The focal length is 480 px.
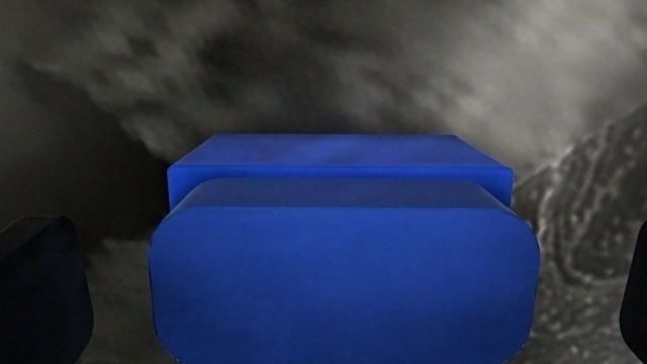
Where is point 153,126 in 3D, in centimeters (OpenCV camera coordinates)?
(-4.3, -1.4, 12.3)

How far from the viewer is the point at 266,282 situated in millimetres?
73

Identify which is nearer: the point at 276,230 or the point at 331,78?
the point at 276,230

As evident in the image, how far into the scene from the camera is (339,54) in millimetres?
119

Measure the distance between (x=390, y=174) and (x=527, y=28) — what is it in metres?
0.060

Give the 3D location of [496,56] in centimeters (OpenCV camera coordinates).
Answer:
(4.3, -3.1, 11.9)

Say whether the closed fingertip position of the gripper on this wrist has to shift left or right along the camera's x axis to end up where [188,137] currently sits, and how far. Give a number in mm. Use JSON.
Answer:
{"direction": "left", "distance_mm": 40}

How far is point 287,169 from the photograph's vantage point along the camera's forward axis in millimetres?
87

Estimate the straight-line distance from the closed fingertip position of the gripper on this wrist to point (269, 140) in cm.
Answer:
3.7

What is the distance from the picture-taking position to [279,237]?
0.071m

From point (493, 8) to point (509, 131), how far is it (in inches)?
1.20

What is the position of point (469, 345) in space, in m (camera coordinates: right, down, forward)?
(0.023, 0.025, 0.075)

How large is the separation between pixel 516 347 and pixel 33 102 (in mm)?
122

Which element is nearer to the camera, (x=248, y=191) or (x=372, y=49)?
(x=248, y=191)

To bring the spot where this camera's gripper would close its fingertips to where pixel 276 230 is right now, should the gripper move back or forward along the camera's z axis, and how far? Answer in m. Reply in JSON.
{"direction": "back", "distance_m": 0.018}

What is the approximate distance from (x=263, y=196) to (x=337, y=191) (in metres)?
0.012

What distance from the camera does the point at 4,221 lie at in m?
0.130

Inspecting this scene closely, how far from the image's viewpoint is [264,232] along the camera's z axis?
2.78 inches

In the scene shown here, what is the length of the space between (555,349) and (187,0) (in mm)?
137

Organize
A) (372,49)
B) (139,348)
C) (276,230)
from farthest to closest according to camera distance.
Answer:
1. (139,348)
2. (372,49)
3. (276,230)

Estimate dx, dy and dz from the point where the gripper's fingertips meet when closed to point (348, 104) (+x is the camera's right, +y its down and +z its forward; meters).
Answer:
(0.001, -0.029, 0.033)

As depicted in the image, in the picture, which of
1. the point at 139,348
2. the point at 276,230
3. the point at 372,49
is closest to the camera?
the point at 276,230

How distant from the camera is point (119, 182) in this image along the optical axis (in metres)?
0.127

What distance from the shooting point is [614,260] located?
13.3cm

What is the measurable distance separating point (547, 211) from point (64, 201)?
0.422 feet

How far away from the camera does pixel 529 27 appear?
4.62 inches
